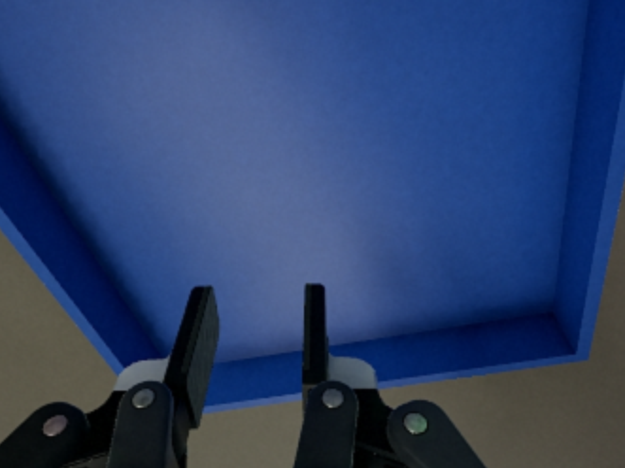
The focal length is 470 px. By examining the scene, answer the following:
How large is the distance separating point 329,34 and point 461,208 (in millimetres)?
118

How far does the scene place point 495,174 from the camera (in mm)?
246

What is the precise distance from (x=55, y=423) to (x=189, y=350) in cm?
3.4

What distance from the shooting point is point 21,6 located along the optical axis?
0.648ft

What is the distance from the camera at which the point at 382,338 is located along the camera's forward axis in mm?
324

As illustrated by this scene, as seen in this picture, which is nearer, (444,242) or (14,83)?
(14,83)

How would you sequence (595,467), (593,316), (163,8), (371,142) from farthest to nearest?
(595,467)
(593,316)
(371,142)
(163,8)

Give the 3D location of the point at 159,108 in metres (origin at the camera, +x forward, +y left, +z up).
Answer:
(0.224, 0.073, 0.060)

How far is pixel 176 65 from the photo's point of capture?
0.695ft

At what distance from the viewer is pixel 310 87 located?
218mm

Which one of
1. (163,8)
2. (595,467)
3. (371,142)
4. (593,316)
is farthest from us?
(595,467)

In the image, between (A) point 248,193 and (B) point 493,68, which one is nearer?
(B) point 493,68

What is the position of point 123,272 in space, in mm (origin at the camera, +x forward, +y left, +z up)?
(288, 116, -24)

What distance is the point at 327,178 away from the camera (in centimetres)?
24.7

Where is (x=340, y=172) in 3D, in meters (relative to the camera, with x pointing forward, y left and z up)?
(0.245, -0.015, 0.032)

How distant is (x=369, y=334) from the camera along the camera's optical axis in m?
0.323

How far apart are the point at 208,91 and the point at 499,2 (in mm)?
133

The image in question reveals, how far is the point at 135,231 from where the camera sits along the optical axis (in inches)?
10.57

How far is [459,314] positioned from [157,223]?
0.656 ft

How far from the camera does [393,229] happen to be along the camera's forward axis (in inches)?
10.54

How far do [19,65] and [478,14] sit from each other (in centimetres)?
20.3
